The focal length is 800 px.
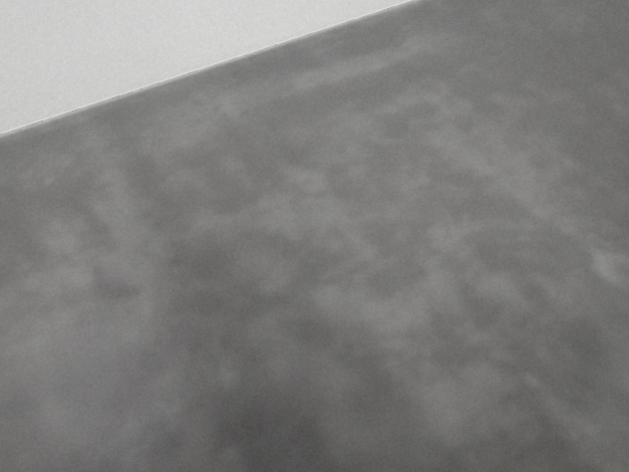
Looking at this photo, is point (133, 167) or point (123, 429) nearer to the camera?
point (123, 429)

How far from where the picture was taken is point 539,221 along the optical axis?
1.098ft

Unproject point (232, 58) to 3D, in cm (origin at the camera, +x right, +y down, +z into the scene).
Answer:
(-4.1, -8.9, 40.7)

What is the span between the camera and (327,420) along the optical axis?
0.28 meters

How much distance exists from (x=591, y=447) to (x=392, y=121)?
0.17m

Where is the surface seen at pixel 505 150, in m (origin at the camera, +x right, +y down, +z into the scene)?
(0.086, -0.039, 0.362)

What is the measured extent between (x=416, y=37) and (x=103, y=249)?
196 mm

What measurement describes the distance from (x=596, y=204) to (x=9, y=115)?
27.0 centimetres

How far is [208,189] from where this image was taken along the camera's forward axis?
35.0 cm

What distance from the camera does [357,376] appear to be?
290mm

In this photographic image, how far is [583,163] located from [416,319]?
0.378ft

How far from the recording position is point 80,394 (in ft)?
0.94

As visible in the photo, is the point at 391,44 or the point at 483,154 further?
the point at 391,44

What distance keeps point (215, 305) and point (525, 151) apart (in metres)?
0.16

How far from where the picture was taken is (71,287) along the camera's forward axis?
12.50 inches

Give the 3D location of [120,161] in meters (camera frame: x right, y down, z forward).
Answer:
(-0.087, -0.034, 0.362)

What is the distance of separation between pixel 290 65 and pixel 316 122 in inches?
1.71

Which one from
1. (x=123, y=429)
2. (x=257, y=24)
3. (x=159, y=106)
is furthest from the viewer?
(x=257, y=24)

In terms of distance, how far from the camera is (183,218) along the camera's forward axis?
0.34 metres

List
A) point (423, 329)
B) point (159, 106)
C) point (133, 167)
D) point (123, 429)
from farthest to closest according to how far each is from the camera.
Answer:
point (159, 106) > point (133, 167) > point (423, 329) > point (123, 429)

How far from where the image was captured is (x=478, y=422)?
27.7cm

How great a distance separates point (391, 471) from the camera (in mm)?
266

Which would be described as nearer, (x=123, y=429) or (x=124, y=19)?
(x=123, y=429)
